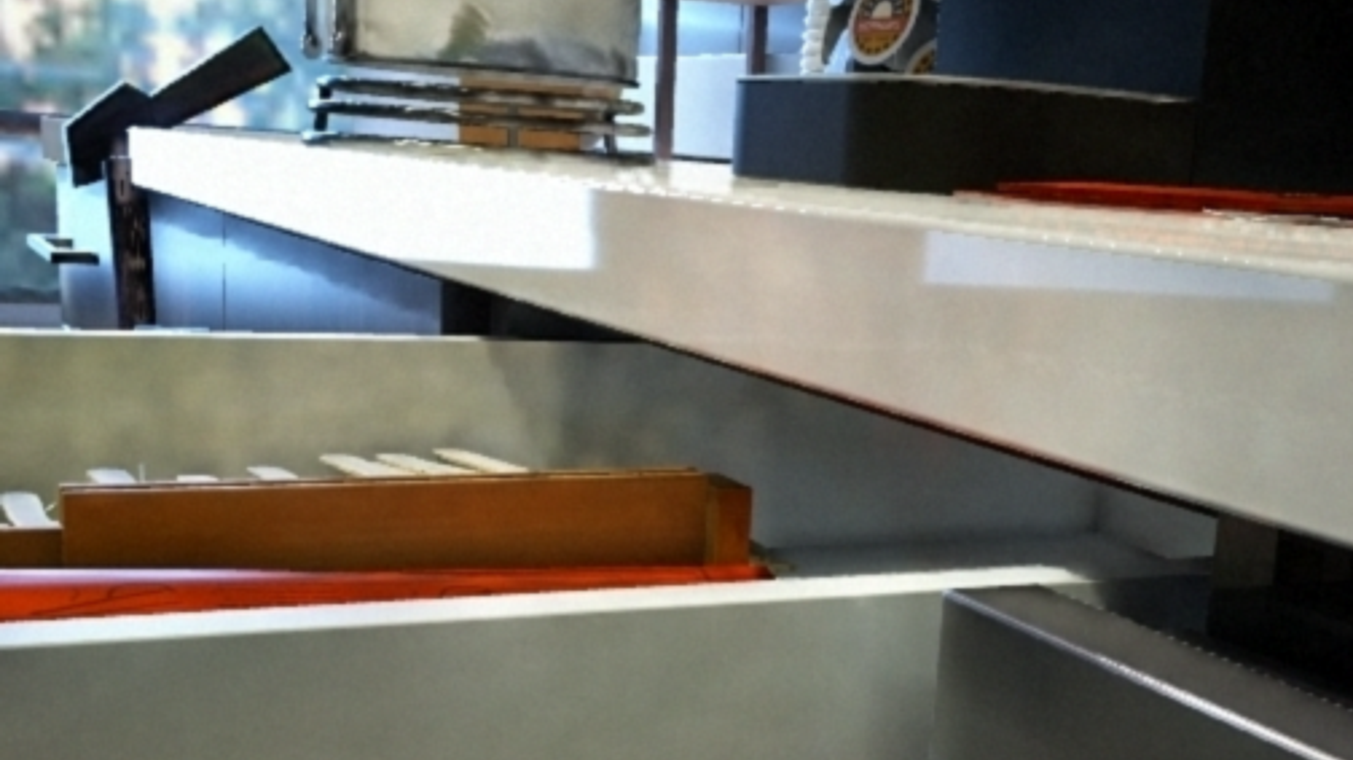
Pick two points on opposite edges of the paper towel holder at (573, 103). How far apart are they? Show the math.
True span ≈ 15.4 cm
Opposite edges: (309, 110), (651, 134)
Apparent span = √((651 − 309)² + (134 − 110)²) = 343 px
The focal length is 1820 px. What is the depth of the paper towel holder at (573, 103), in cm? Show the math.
Distance from the camera = focal length × true span ÷ apparent span = 1820 × 15.4 ÷ 343 = 81.7 cm
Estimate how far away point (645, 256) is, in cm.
48.2
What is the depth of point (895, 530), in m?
0.748
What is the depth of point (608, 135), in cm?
83.1
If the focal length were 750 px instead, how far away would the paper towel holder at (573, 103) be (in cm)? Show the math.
Distance from the camera = focal length × true span ÷ apparent span = 750 × 15.4 ÷ 343 = 33.7 cm
